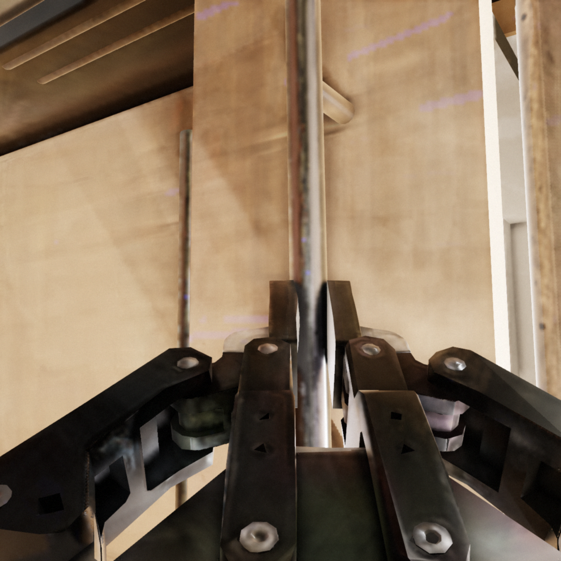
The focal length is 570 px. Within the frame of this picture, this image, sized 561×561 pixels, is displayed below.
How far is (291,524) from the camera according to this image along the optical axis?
0.278 ft

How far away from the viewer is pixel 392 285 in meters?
0.193

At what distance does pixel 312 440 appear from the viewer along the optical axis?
0.167 meters

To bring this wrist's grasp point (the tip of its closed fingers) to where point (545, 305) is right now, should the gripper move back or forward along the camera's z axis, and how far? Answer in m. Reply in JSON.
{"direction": "forward", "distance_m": 0.025}

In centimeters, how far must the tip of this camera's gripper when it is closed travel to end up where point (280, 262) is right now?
4.3

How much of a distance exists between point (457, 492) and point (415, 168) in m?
0.120

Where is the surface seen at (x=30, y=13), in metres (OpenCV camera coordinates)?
(-0.145, -0.155, 0.332)

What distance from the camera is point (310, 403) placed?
16.8 cm

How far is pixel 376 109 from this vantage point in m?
0.204

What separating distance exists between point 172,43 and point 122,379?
27.3 centimetres

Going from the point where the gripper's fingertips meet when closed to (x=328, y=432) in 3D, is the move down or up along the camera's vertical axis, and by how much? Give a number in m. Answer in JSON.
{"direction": "down", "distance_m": 0.036}

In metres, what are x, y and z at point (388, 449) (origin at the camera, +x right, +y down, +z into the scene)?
(0.019, 0.029, 0.099)

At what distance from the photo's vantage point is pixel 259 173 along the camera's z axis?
23.1 cm

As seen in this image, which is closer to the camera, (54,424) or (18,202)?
(54,424)

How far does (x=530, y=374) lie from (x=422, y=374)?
1.679ft

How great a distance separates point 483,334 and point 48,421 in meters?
0.344

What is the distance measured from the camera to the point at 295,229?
0.177 m

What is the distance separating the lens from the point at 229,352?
0.144m

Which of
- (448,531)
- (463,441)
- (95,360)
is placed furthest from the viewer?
(95,360)

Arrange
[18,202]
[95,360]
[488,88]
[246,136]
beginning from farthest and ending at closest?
[18,202], [95,360], [246,136], [488,88]

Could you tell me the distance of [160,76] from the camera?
1.255ft

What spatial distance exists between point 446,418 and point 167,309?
0.824 feet

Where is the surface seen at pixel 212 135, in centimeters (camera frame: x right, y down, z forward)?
(-3.0, -6.3, 24.8)

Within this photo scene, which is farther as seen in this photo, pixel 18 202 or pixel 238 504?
pixel 18 202

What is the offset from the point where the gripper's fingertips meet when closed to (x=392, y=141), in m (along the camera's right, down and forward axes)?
(0.030, -0.057, 0.018)

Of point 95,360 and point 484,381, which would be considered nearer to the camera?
point 484,381

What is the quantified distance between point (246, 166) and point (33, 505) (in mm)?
167
